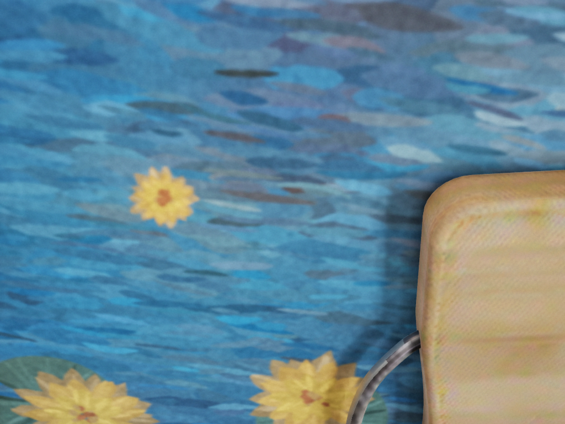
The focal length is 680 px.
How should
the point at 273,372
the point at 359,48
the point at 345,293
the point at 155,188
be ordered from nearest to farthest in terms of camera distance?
the point at 359,48 < the point at 155,188 < the point at 345,293 < the point at 273,372

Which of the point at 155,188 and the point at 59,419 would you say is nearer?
the point at 155,188

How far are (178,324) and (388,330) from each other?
0.254ft

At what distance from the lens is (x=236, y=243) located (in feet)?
0.738

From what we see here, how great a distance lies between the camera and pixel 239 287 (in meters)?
0.237

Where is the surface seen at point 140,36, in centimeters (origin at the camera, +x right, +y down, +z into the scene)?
(-3.8, -4.7, 18.2)

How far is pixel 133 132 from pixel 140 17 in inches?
1.38

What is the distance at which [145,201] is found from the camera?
0.215m

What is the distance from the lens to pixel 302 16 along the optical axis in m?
0.179

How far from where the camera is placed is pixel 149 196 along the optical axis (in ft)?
0.701

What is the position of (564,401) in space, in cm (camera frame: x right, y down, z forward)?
(10.3, 6.9, 24.8)

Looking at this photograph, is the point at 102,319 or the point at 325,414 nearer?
the point at 102,319

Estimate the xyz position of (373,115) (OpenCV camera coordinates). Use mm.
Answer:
(26, -28, 196)

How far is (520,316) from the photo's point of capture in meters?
0.222

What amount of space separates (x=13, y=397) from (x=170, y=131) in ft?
0.472

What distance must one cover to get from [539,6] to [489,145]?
43 millimetres

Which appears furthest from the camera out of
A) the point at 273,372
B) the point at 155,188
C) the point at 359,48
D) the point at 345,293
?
the point at 273,372

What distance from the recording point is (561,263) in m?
0.208

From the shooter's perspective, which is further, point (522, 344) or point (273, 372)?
point (273, 372)

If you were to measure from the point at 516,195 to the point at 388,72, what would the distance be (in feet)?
0.171

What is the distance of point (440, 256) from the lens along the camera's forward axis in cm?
20.7

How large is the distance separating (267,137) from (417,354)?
110mm

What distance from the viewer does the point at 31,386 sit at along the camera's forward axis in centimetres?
26.9
